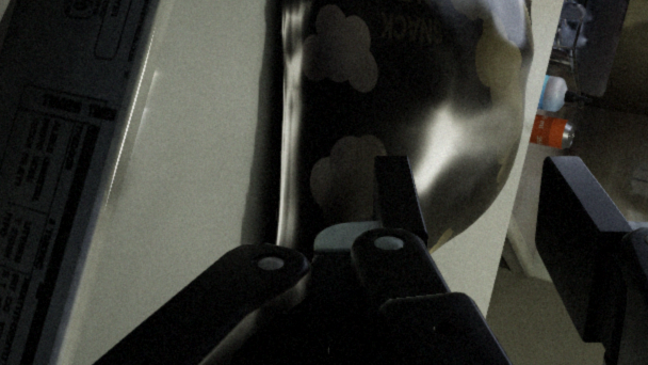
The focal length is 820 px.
Could you estimate how far the surface at column 531, row 49 is from the camera? I need it in inches. Roughly is fine. Answer: 11 inches
By what amount is the dish rack at column 560, row 60 deeper than the surface at column 340, row 44? I need it in inches. Roughly is fine. Answer: 57 inches
Estimate the distance that separates the dish rack at column 560, row 60 and the surface at column 258, row 346. I need it in inches. Roughly is fine. Answer: 64 inches
what is distance of the surface at column 258, row 346 to the camera
I need it in inches. Roughly is fine. Answer: 5 inches
What's the camera depth reading for the surface at column 302, row 291? I need it in inches. Roughly is fine. Answer: 5 inches
i need the depth for the surface at column 378, row 84
I need it in inches. Roughly is fine. Answer: 8 inches
Give the depth of the surface at column 162, row 151 relative to the camera. I need it in inches. Roughly is fine. Answer: 6 inches
